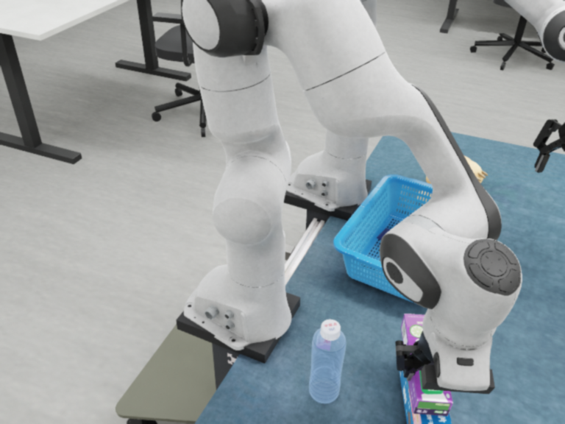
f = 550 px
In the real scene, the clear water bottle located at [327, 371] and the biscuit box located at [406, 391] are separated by 16.3 centimetres, point to point.
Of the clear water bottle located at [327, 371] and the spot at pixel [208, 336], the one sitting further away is the spot at pixel [208, 336].
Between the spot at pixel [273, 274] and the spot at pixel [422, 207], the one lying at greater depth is the spot at pixel [273, 274].
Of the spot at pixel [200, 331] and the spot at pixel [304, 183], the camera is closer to the spot at pixel [200, 331].
